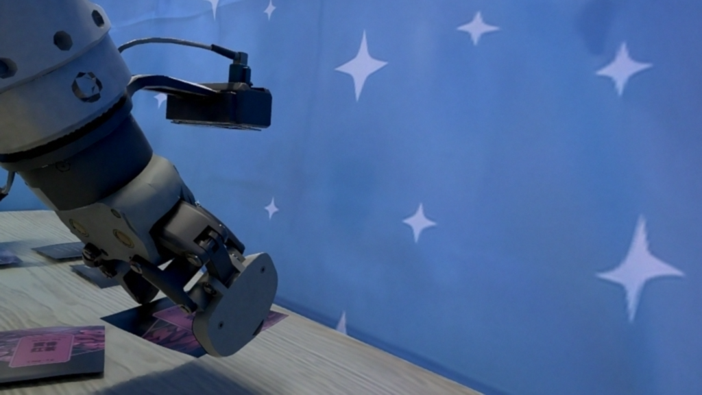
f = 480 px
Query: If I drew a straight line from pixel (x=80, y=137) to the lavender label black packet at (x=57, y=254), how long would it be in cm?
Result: 46.9
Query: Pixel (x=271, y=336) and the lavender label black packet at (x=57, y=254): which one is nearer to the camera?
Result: pixel (x=271, y=336)
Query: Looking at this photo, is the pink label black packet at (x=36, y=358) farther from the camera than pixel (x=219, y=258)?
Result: yep
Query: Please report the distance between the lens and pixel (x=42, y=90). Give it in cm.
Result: 18.5
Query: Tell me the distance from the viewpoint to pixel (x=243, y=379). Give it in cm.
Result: 34.5
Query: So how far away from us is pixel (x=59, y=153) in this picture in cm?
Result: 20.1
